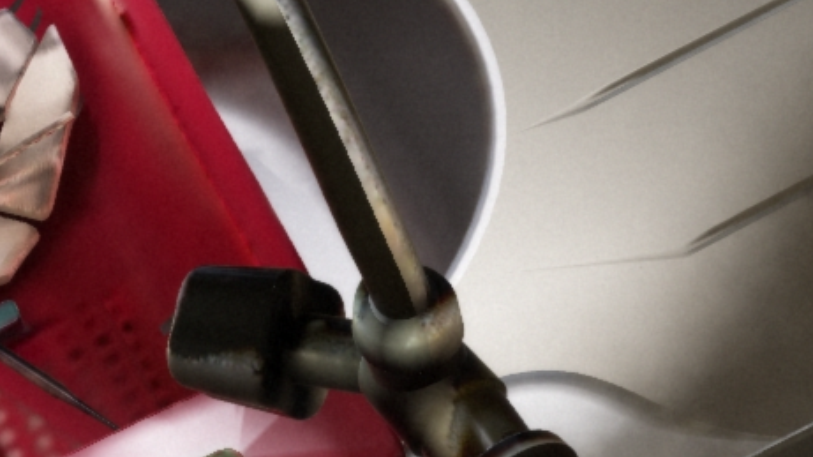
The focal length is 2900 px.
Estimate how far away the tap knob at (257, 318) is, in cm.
81.1
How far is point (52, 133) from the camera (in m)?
1.05
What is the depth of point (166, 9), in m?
1.20
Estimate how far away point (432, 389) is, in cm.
79.1
